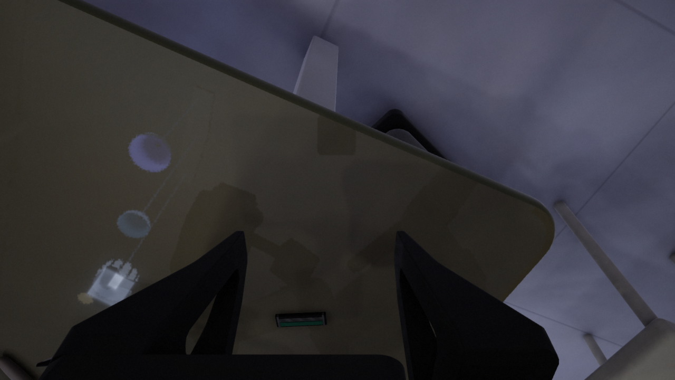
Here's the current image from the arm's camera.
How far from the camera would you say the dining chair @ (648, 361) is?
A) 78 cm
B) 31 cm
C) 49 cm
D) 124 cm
A) 78 cm
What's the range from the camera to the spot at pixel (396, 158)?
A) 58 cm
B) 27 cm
B) 27 cm
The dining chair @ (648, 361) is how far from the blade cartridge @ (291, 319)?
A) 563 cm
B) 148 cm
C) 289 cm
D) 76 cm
D) 76 cm
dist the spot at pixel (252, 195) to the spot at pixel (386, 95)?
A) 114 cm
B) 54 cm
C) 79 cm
C) 79 cm
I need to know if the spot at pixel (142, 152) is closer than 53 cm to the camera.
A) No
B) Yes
B) Yes
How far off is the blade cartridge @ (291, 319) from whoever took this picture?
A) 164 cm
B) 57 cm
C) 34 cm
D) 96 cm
C) 34 cm
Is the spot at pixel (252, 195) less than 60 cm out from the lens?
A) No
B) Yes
B) Yes
